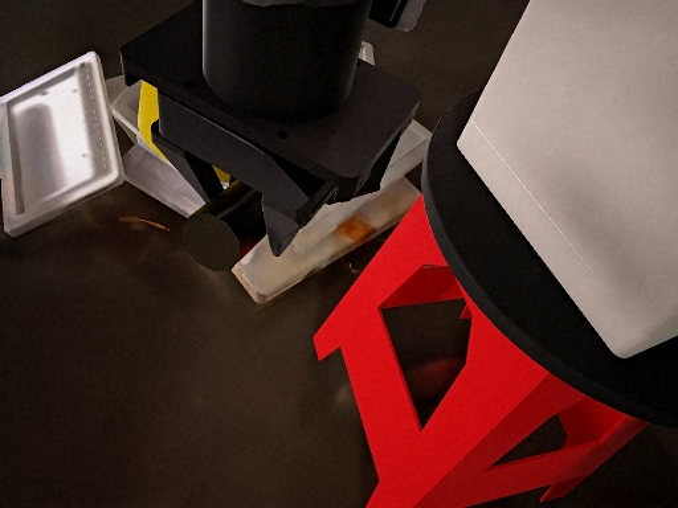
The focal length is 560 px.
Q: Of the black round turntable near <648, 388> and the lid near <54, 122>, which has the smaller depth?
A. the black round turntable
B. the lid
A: A
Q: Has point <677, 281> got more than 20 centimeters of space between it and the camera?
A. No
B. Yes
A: B
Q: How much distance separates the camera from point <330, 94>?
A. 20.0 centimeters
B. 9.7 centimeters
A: A
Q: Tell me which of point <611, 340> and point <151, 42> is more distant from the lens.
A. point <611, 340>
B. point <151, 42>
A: A
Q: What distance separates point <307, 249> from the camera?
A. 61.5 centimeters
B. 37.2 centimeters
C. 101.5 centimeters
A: C
